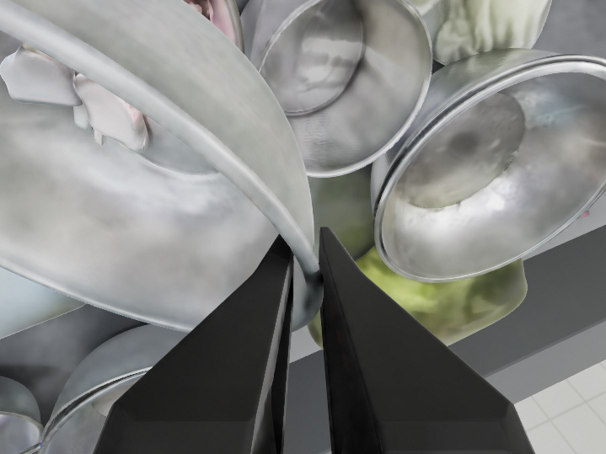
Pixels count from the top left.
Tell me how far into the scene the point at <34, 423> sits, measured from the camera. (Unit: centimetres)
39.9
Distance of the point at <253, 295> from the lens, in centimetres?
7.4
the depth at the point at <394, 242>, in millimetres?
389
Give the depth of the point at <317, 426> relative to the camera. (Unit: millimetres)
1253
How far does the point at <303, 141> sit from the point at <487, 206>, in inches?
10.1
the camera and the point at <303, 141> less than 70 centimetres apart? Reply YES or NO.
YES
